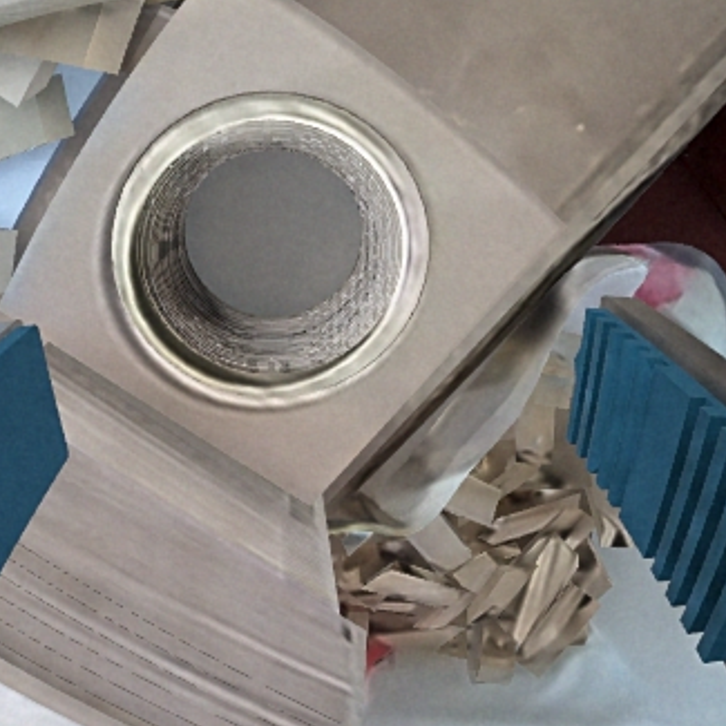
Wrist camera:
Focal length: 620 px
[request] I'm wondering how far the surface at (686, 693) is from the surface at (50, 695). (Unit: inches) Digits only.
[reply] 17.0
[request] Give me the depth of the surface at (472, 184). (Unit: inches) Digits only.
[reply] 6.8
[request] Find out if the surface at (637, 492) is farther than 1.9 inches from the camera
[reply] Yes.
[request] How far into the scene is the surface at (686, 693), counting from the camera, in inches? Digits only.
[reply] 14.1
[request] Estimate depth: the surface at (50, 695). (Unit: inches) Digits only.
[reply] 3.5
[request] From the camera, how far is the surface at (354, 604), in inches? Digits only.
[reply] 19.9
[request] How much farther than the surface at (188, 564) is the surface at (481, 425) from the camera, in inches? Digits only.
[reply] 6.8
